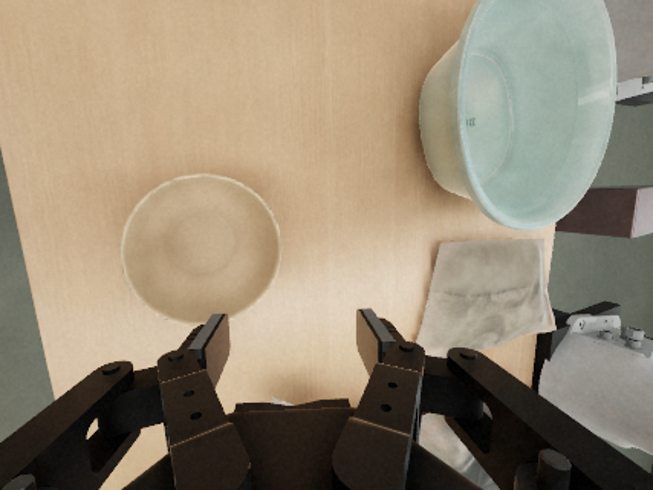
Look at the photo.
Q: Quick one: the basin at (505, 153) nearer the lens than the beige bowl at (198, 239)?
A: no
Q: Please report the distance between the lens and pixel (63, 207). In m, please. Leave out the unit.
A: 0.185
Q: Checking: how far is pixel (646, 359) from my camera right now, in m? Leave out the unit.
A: 0.429
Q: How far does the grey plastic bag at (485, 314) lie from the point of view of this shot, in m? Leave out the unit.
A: 0.375
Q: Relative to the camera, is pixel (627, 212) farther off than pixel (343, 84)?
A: yes
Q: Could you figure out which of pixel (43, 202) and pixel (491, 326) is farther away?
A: pixel (491, 326)
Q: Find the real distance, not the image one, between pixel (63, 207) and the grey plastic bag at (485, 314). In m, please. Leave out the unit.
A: 0.429
